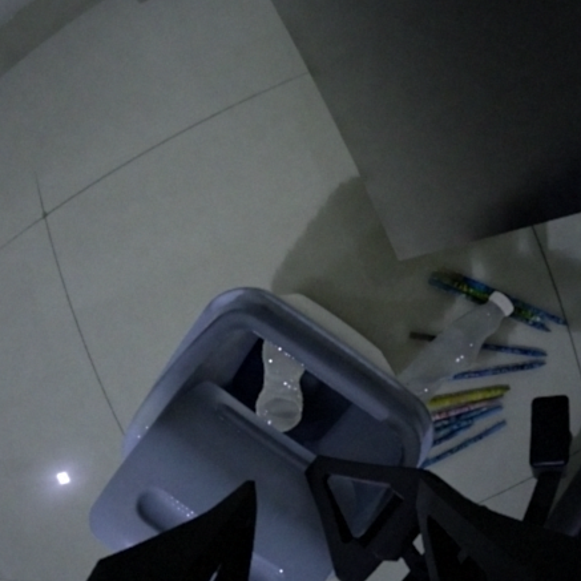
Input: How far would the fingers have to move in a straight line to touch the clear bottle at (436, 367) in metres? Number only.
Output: 0.314
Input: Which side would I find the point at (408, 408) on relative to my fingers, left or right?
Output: right
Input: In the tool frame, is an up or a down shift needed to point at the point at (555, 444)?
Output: down
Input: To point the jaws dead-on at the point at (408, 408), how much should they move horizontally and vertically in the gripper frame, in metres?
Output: 0.050 right, then 0.022 down
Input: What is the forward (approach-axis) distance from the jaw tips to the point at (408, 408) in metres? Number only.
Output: 0.106
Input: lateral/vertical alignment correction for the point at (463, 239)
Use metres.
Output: 0.061 right, then 0.085 up
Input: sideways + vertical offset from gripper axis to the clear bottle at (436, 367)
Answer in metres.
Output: 0.123 right, then 0.068 down
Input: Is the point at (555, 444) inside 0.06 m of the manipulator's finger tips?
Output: no
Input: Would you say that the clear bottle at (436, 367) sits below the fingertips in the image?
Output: no
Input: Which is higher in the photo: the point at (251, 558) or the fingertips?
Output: the fingertips
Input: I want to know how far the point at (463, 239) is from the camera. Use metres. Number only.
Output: 0.180
